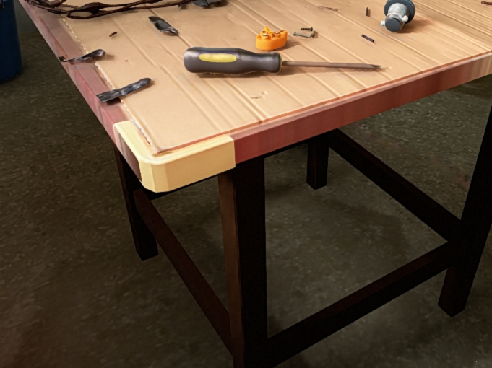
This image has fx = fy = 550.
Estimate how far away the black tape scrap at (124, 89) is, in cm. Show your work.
Physical size ≈ 5.0 cm
Edge pixels: (99, 98), (150, 80)
Size in the image = sqrt((150 - 99)^2 + (98 - 80)^2) = 54 px
Distance = focal length * physical size / size in the image = 550 * 5.0 / 54 = 50.9 cm
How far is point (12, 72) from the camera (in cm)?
189.7
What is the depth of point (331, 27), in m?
0.61
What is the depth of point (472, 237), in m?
0.99
